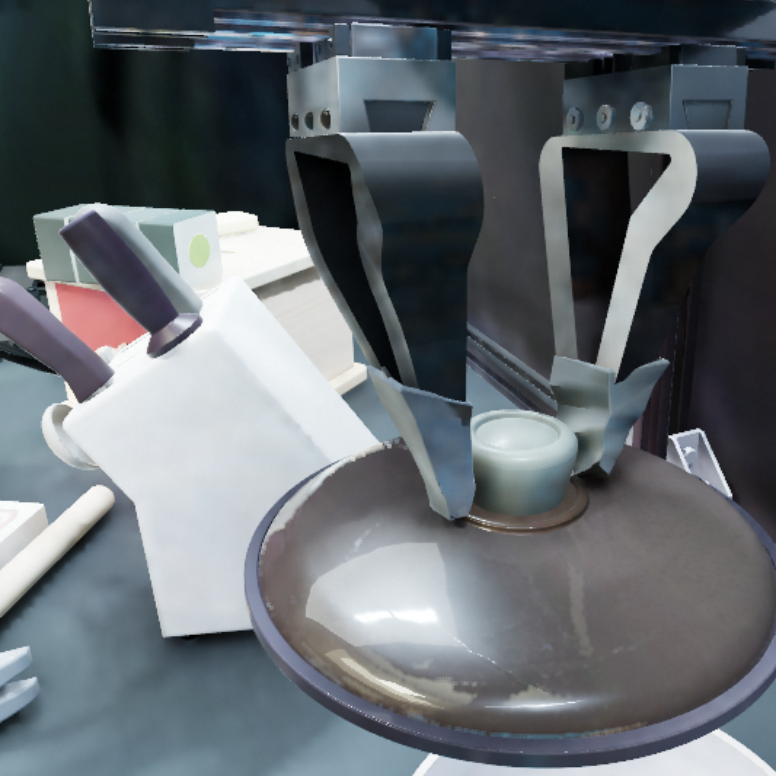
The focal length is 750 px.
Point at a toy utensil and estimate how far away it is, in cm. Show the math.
Location: (86, 233)
Edges: (84, 212), (180, 343)
Span in pixels = √((180 − 84)² + (343 − 212)²) = 162 px
Physical span ≈ 5.3 cm
Distance = focal length × physical span / span in pixels = 750 × 5.3 / 162 = 24.5 cm
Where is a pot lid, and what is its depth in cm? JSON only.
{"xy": [673, 613], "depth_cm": 13.3}
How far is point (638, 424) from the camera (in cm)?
38.5
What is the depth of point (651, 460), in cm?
19.2
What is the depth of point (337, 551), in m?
0.15
